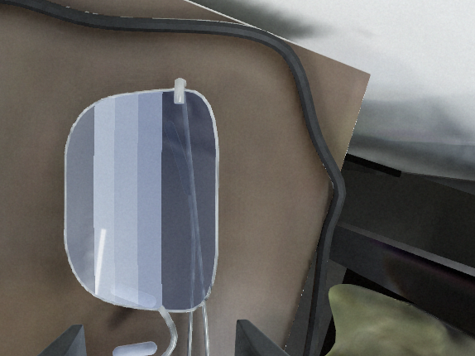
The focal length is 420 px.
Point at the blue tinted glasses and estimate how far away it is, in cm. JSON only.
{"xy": [115, 251], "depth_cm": 11.4}
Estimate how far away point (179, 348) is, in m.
0.135
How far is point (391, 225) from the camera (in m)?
0.668
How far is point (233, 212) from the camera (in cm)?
13.4
